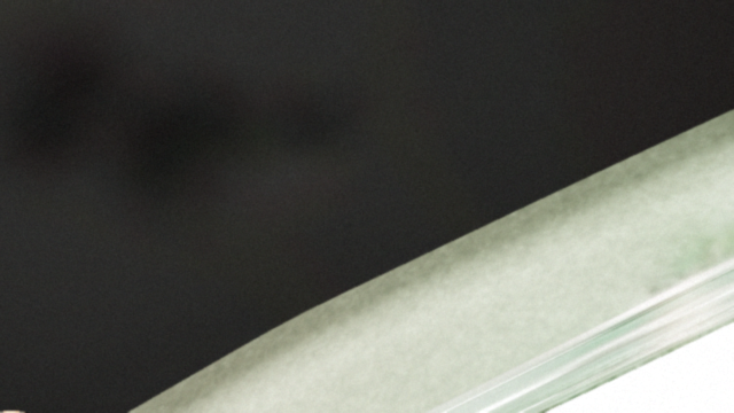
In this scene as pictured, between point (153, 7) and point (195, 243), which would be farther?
point (195, 243)

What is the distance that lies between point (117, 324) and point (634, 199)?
78.3 centimetres

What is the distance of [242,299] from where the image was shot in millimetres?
1170

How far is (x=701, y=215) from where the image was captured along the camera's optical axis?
3.612 ft

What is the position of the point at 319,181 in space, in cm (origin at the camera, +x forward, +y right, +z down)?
(105.8, -6.3, -3.3)

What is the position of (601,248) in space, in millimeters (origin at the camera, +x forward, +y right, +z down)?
(1156, 339, 61)

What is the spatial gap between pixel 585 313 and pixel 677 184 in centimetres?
25.8

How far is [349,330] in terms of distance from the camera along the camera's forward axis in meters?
1.328

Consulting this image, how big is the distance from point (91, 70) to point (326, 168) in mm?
311

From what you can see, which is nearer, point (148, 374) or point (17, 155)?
point (17, 155)

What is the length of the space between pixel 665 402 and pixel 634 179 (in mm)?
1082

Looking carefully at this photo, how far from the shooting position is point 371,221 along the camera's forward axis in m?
1.107

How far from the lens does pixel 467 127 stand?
1030 mm

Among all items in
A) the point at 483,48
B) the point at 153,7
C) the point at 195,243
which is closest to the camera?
the point at 153,7

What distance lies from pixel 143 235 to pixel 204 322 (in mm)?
182

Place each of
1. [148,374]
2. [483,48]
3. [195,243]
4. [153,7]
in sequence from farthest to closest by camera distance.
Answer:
[148,374], [195,243], [483,48], [153,7]

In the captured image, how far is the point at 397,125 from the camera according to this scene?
1019mm

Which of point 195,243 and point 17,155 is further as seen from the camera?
point 195,243

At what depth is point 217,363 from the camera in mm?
1467

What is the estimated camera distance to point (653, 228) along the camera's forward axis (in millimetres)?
1130

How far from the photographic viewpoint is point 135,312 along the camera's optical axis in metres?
1.146

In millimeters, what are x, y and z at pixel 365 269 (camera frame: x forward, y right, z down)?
(1164, -2, 91)

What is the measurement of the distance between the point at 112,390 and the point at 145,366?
0.069m
